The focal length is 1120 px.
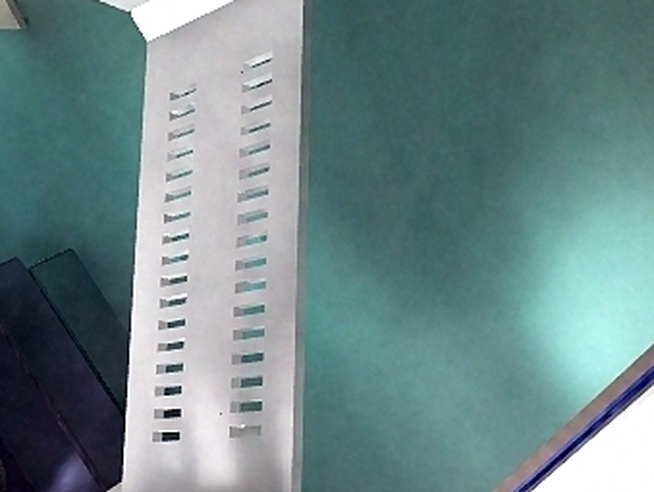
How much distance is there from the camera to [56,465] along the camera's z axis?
427 millimetres

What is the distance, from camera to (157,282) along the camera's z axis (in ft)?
0.842

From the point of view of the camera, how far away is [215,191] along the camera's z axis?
24.7 cm

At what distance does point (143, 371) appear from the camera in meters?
0.254

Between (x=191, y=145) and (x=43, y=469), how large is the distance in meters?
0.212

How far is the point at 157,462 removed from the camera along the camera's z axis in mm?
245

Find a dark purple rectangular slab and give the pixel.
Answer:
(51, 338)

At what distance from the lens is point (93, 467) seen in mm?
432

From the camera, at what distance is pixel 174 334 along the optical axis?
0.248 m

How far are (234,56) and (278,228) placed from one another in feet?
0.149

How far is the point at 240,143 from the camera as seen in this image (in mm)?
243

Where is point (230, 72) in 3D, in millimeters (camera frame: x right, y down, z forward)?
(-22, -39, 251)

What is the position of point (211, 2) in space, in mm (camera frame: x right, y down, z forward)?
(-27, -56, 259)
